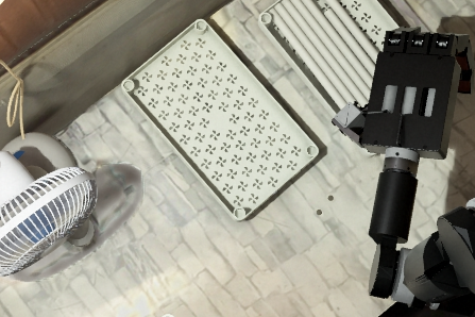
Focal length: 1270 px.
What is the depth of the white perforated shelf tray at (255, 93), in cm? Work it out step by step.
Real span ≈ 26.8 cm
Edges: (159, 50), (280, 189)
Apparent span = sqrt((280 - 159)^2 + (189 - 50)^2) = 184 px
Depth = focal length * real span / apparent span = 1270 * 26.8 / 184 = 185.0 cm
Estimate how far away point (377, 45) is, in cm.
186.0
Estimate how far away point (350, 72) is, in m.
1.837
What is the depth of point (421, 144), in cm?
163.1
